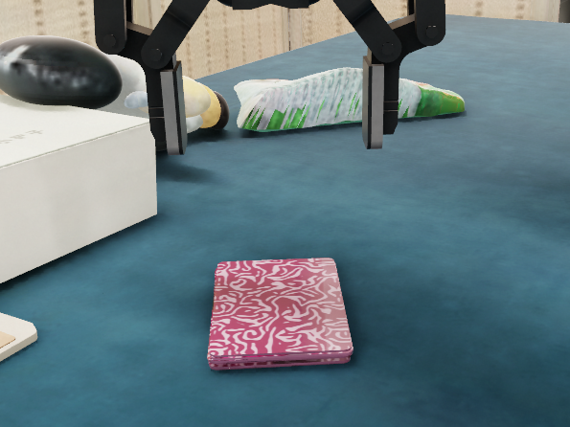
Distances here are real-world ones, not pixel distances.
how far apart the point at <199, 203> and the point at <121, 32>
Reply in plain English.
It comes to 18.1 centimetres.
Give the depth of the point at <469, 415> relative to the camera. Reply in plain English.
Close to 29.7 centimetres.
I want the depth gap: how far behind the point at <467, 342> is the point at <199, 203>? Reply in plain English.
Estimated 15.8 centimetres.
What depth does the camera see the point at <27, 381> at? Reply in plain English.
Its depth is about 32.6 centimetres.
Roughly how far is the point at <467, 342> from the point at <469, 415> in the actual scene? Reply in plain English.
Somewhere around 5.2 centimetres.
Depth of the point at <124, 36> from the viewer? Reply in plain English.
Depth: 33.5 centimetres.
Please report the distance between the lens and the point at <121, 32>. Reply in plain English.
Its depth is about 33.5 centimetres.
